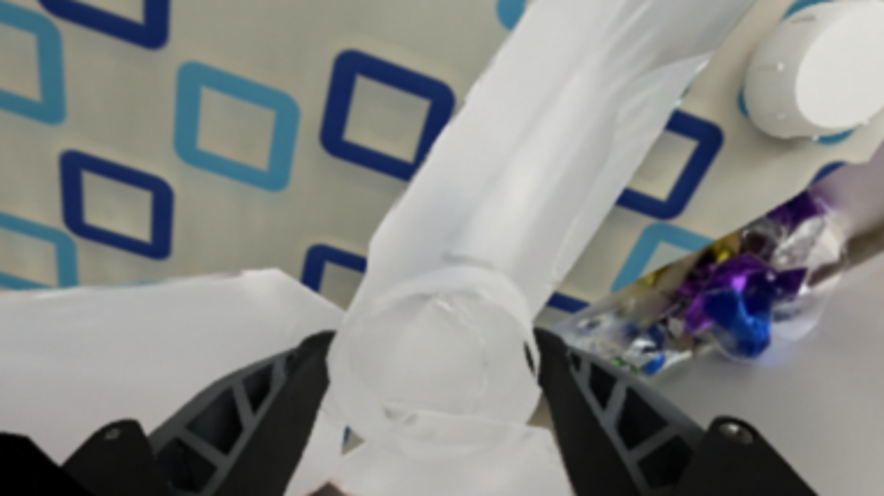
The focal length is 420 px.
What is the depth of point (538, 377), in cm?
13.0
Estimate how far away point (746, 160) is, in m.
0.17
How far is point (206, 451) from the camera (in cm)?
7.9
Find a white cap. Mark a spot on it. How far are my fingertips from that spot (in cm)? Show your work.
Where the fingertips would meet: at (433, 351), depth ≈ 13.9 cm
White cap: at (843, 63), depth ≈ 14.0 cm
Forward = object depth - fingertip depth = 14.0 - 13.9 = 0.1 cm
Right of the fingertips ≈ 13.7 cm
Down from the fingertips ≈ -9.6 cm
Distance = √(forward² + right² + down²) = √(0.1² + 13.7² + (-9.6)²) = 16.7 cm
